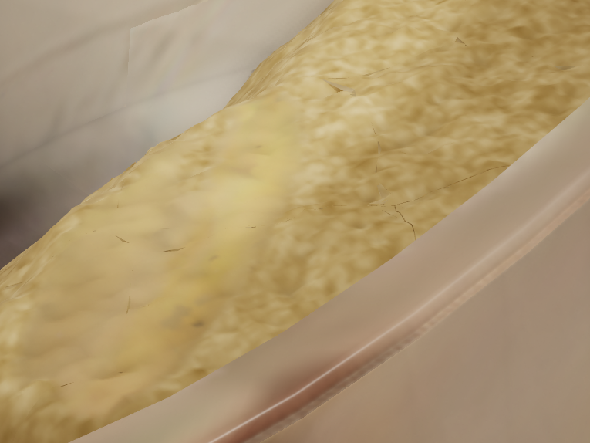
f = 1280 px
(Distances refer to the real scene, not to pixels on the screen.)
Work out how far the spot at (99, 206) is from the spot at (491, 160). 83mm
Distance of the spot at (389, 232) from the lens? 249mm
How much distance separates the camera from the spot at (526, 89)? 287mm
